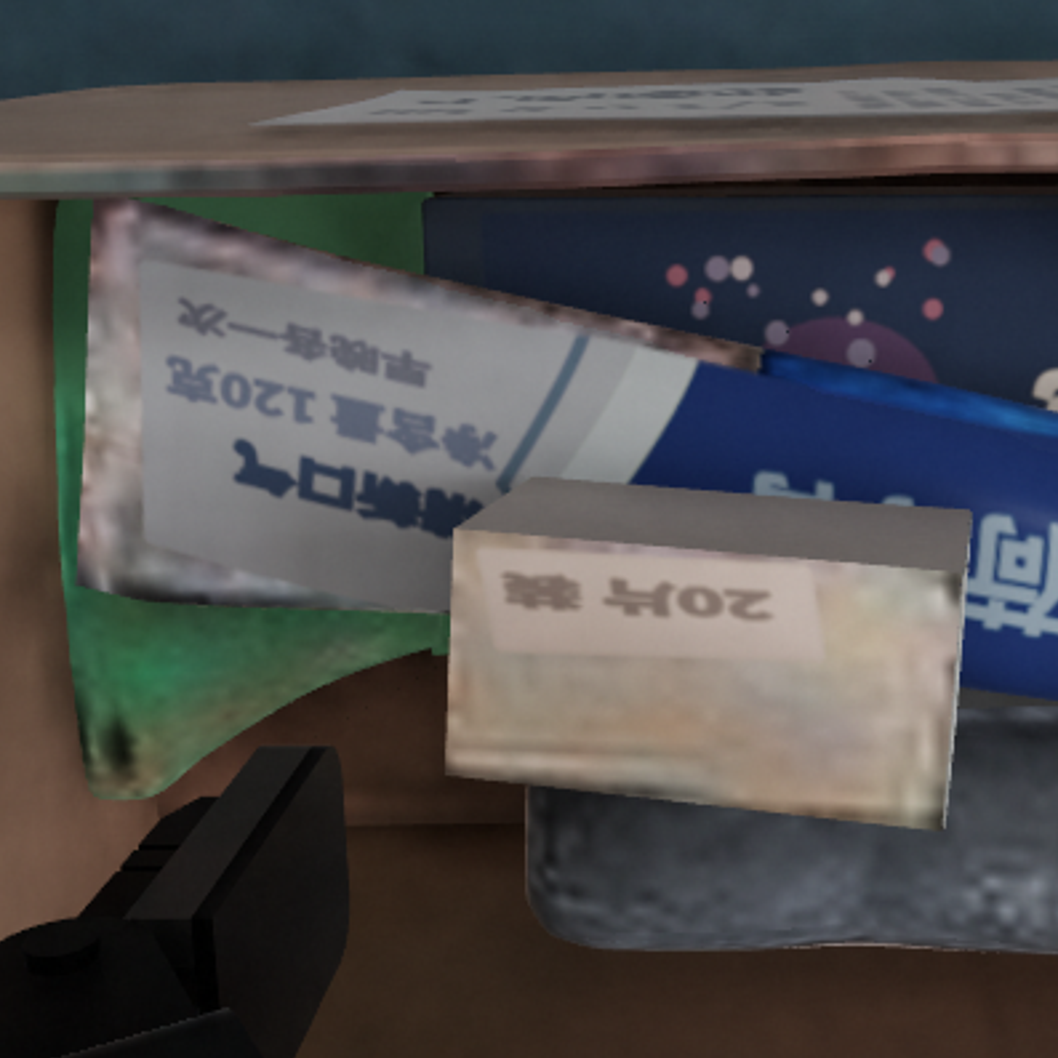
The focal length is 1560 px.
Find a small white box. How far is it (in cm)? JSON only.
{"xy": [659, 667], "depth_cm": 18.5}
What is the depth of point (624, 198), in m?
0.224
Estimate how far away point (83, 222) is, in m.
0.243
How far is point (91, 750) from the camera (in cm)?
25.5
